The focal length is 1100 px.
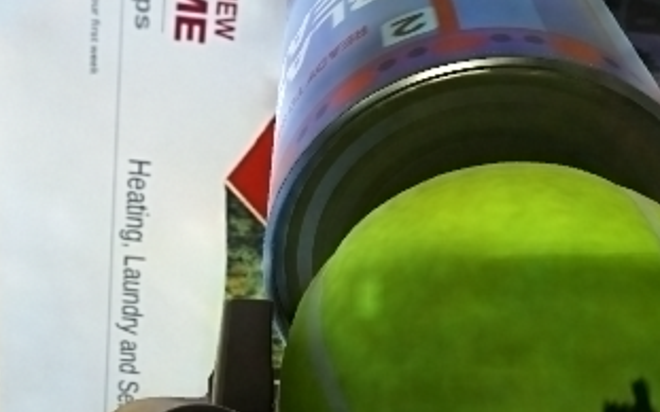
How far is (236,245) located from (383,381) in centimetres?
18.2

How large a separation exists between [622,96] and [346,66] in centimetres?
4.3

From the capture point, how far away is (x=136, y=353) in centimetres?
32.5

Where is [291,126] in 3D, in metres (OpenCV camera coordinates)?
(-0.006, -0.013, 0.184)

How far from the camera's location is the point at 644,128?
0.168 metres

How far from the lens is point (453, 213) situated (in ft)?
0.448

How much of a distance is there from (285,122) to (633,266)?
0.079 metres

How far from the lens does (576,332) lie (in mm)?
123

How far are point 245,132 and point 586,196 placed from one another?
162 mm

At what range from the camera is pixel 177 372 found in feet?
1.079

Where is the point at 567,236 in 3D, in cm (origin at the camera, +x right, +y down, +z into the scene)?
(2.8, 0.4, 13.0)

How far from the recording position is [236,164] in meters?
0.294

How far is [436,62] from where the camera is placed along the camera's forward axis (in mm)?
161

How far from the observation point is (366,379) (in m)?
0.130

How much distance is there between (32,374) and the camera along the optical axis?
1.078 feet

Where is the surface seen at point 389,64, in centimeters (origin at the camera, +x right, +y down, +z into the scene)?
(0.9, -2.2, 16.8)
